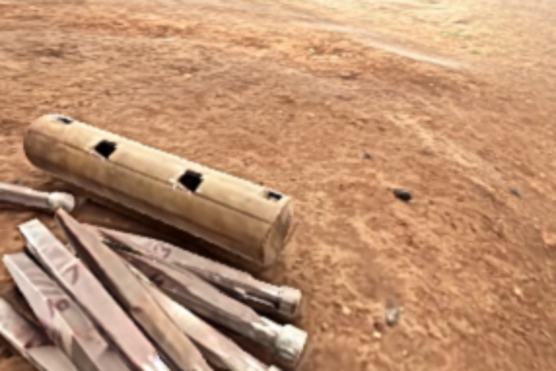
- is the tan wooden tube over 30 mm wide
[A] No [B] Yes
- [B]
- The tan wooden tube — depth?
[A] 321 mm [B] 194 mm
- [A]
